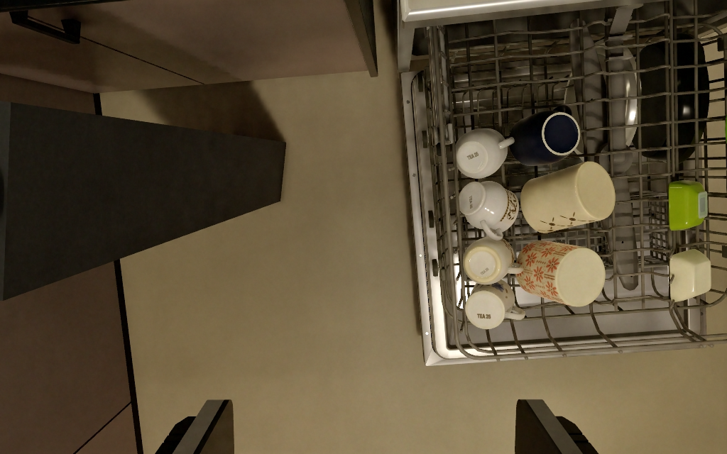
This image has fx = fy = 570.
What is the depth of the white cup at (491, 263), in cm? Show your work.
Real size: about 6.3 cm
Edges: (481, 238), (498, 281)
Size in the image = sqrt((498 - 481)^2 + (281 - 238)^2) = 46 px
Depth = focal length * real size / size in the image = 570 * 6.3 / 46 = 78.1 cm
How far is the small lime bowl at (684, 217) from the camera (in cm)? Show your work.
Real size: about 7.0 cm
Edges: (688, 180), (688, 228)
Size in the image = 228 - 180 = 48 px
Depth = focal length * real size / size in the image = 570 * 7.0 / 48 = 83.1 cm
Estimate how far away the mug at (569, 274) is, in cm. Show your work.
Real size: about 12.0 cm
Edges: (516, 261), (604, 283)
Size in the image = sqrt((604 - 516)^2 + (283 - 261)^2) = 91 px
Depth = focal length * real size / size in the image = 570 * 12.0 / 91 = 75.2 cm
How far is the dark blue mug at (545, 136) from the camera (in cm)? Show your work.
Real size: about 9.6 cm
Edges: (509, 149), (578, 126)
Size in the image = sqrt((578 - 509)^2 + (149 - 126)^2) = 73 px
Depth = focal length * real size / size in the image = 570 * 9.6 / 73 = 75.0 cm
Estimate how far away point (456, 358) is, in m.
1.205
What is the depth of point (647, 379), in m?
1.364
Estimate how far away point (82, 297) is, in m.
1.195
